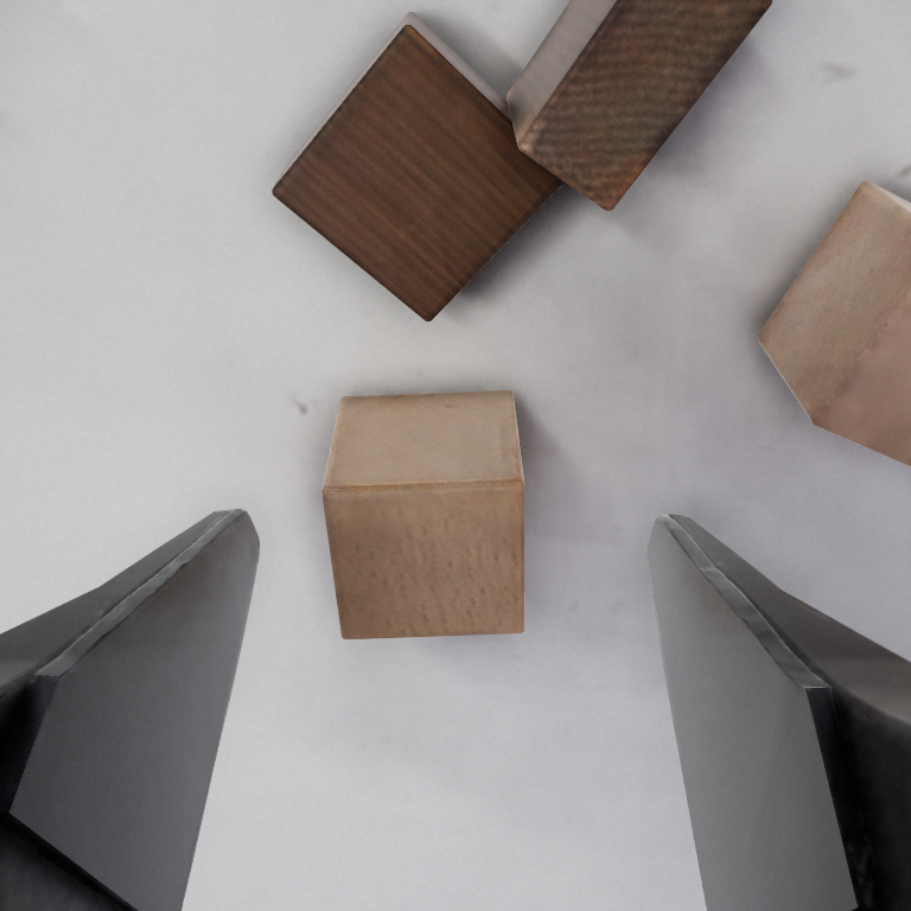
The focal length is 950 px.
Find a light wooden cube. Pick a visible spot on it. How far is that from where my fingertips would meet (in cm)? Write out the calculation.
Where the fingertips would meet: at (447, 498), depth ≈ 14.8 cm
Light wooden cube: at (412, 492), depth ≈ 14.2 cm
Forward = object depth − fingertip depth = 14.2 − 14.8 = -0.6 cm
Right of the fingertips ≈ -0.5 cm
Down from the fingertips ≈ -0.1 cm
Total distance = √(forward² + right² + down²) = √((-0.6)² + (-0.5)² + (-0.1)²) = 0.8 cm
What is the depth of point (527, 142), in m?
0.116
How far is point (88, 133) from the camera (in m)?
0.144
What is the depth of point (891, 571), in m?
0.189
